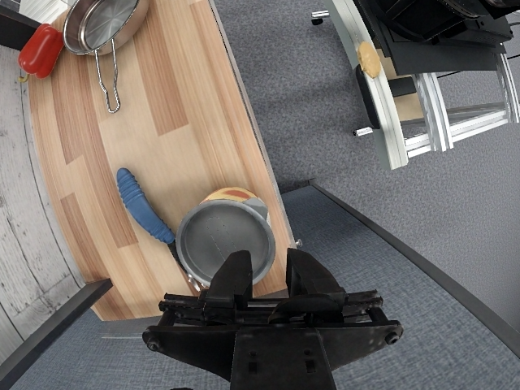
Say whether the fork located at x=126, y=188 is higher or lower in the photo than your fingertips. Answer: higher
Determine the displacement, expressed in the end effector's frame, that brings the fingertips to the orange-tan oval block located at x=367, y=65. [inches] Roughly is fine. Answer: right 3 / up 6 / forward 2
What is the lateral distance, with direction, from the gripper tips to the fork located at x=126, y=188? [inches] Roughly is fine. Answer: left 5
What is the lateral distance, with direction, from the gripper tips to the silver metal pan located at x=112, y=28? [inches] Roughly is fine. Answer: left 6
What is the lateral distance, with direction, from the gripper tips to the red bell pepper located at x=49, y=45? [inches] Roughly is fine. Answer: left 9
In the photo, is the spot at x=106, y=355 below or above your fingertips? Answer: below
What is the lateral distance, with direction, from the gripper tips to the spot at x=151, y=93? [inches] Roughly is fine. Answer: left 4
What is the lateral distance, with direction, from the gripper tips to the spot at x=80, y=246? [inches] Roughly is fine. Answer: left 8
